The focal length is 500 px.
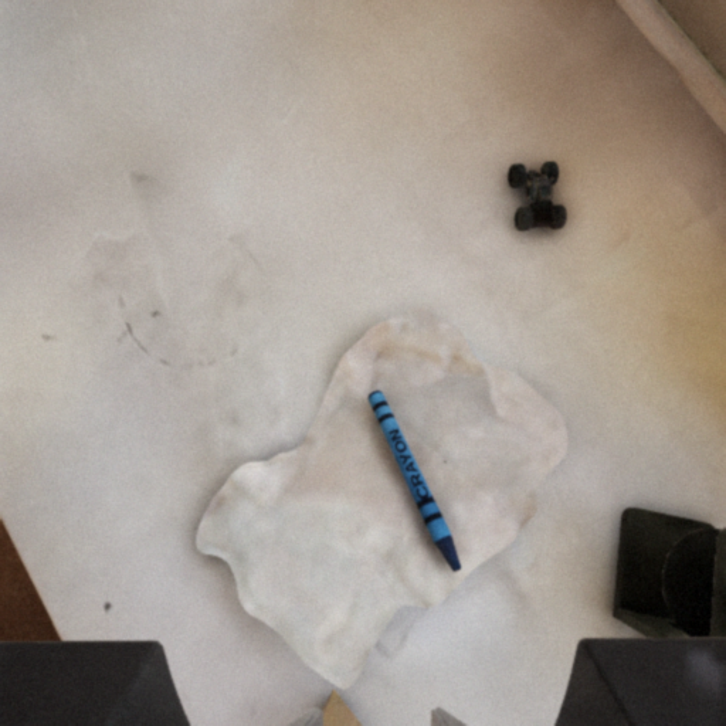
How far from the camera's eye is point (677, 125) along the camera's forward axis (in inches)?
11.56

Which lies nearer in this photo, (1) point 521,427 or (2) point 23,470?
(1) point 521,427

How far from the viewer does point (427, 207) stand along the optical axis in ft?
0.914

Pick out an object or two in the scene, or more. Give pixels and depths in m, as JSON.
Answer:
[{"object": "blue crayon", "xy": [413, 484], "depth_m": 0.210}, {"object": "small black toy", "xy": [546, 175], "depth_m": 0.273}]

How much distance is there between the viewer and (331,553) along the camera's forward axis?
0.211m

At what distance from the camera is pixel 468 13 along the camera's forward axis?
30.2cm

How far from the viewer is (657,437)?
0.260 m

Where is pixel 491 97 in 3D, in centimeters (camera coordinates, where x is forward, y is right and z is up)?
(29.2, 7.5, 15.6)

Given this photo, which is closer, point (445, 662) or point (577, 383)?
point (445, 662)

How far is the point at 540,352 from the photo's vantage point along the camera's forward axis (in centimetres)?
26.6

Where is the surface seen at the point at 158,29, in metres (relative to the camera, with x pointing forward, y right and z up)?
(0.292, -0.121, 0.196)

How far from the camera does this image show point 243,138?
0.282m

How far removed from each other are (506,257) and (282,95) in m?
0.159

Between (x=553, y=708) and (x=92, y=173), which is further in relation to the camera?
(x=92, y=173)

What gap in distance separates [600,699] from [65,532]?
26.4 centimetres

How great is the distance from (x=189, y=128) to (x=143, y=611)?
25.5 centimetres

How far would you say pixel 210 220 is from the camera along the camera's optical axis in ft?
0.894

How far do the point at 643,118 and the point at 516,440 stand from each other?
0.712 feet
